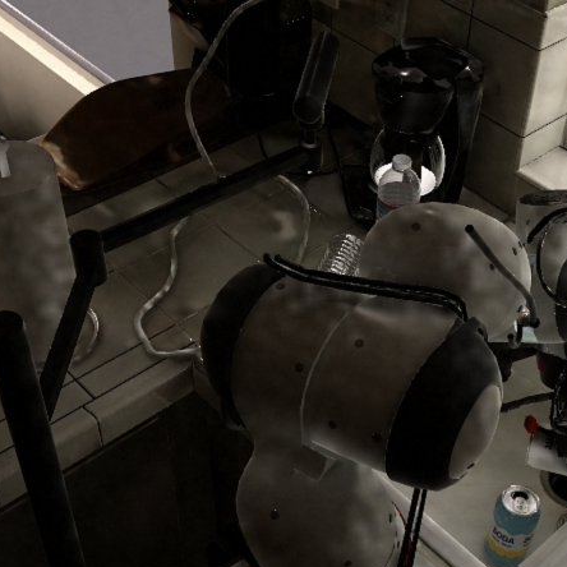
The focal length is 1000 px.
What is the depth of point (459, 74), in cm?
151.9
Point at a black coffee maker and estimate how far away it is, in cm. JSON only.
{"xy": [408, 96], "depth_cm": 148.0}
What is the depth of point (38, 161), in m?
1.215
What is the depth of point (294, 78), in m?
1.839
